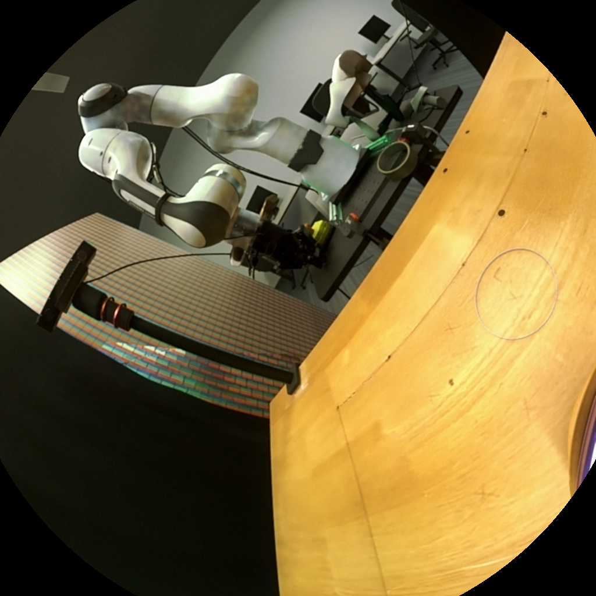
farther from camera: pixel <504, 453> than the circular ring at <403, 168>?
No
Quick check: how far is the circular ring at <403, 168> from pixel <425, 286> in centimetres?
26.0
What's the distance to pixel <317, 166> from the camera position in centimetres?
49.2
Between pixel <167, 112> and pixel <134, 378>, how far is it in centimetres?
68.6
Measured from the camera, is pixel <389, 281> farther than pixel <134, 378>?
No
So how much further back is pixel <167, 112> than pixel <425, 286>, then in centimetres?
12.7
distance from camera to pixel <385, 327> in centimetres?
26.8
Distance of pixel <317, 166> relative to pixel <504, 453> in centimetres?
58.9
